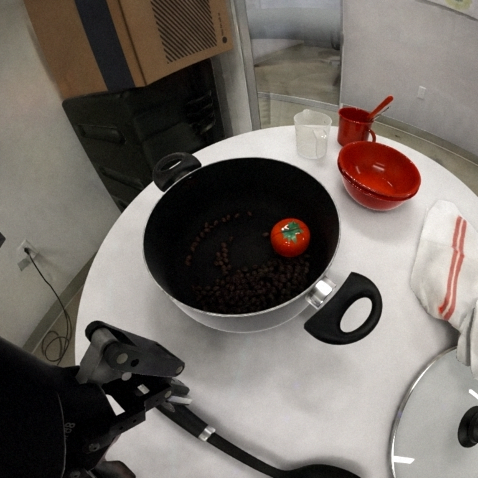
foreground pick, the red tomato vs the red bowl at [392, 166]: The red tomato.
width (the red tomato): 56 millimeters.
